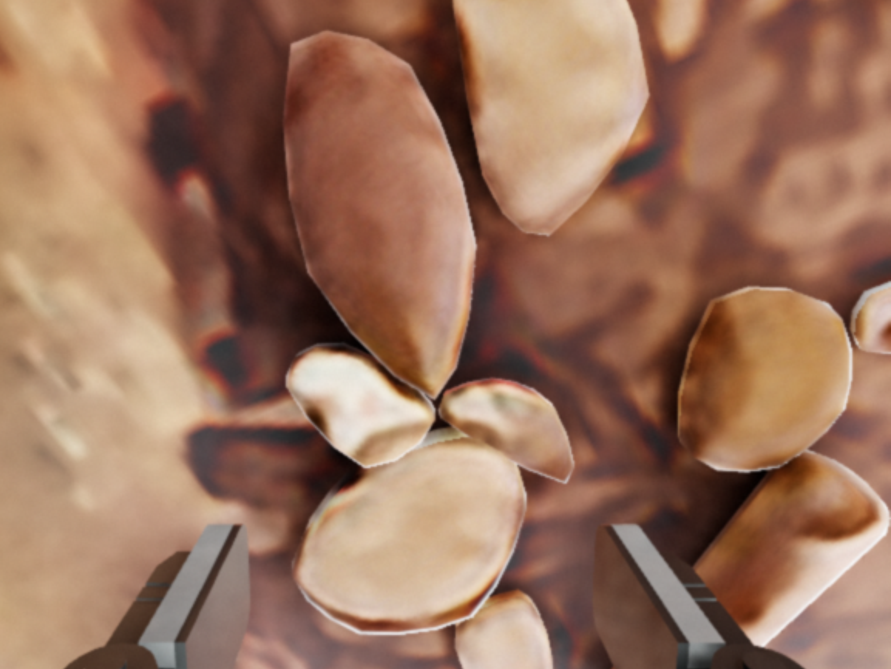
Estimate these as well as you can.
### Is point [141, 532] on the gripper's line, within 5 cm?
No

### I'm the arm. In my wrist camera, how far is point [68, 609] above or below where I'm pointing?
Down by 2.6 cm

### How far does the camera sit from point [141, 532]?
15.1 cm

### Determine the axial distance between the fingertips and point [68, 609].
2.5 cm

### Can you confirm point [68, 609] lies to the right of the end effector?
No

